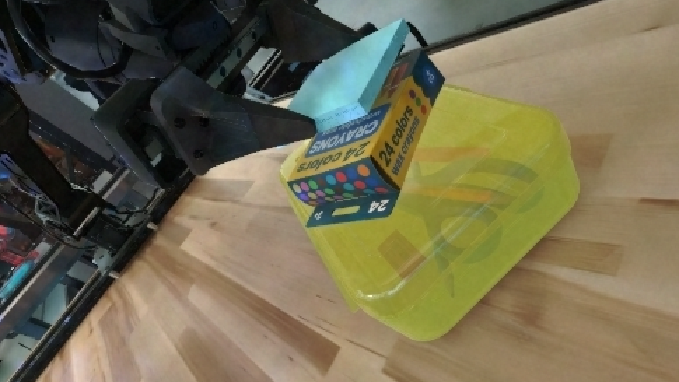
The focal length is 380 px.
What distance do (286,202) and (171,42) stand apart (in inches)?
9.32

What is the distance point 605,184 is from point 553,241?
0.041m

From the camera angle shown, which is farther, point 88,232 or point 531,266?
point 88,232

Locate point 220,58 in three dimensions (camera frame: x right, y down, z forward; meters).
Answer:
(-0.075, -0.084, 0.250)

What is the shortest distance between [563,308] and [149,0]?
10.18 inches

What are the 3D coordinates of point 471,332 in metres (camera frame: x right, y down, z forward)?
(0.069, 0.074, 0.194)

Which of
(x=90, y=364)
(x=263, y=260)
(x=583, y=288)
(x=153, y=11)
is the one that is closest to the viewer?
(x=583, y=288)

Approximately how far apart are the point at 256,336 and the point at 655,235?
280 millimetres

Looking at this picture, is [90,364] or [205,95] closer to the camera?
[205,95]

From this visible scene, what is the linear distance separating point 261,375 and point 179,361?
0.139 metres

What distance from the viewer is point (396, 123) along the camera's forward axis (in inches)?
8.40

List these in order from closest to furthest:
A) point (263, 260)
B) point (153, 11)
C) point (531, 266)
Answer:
1. point (531, 266)
2. point (153, 11)
3. point (263, 260)

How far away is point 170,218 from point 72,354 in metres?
0.261

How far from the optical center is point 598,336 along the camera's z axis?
0.506 ft

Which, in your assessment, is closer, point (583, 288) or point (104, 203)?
point (583, 288)

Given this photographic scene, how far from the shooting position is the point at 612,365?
0.475ft

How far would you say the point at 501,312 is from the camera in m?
0.189

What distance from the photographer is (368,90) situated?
192 mm

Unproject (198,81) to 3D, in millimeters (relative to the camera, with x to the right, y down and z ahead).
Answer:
(-74, -57, 206)

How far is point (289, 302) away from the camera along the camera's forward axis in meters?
0.316

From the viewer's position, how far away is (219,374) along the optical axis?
1.047 feet

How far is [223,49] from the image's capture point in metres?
0.254

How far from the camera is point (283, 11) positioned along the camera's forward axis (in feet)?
0.859
